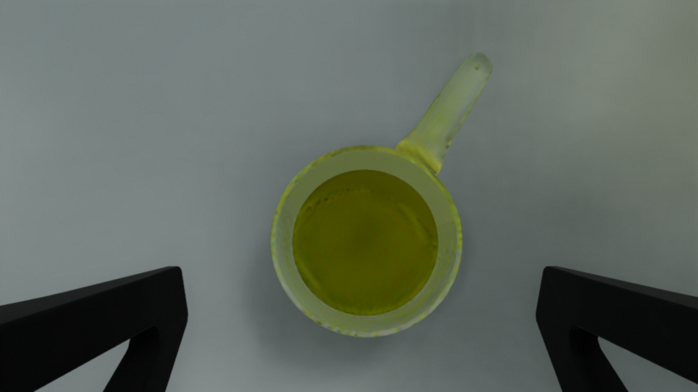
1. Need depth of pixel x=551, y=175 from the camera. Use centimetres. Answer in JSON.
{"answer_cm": 16.0}
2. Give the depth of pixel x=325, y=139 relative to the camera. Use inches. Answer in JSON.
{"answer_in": 6.4}
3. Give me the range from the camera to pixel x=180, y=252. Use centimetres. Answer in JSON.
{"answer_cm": 15.7}
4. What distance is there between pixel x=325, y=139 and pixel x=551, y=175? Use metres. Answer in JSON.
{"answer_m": 0.085}
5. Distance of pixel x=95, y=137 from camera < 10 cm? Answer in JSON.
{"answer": false}
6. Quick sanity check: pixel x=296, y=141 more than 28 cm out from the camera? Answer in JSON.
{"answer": false}
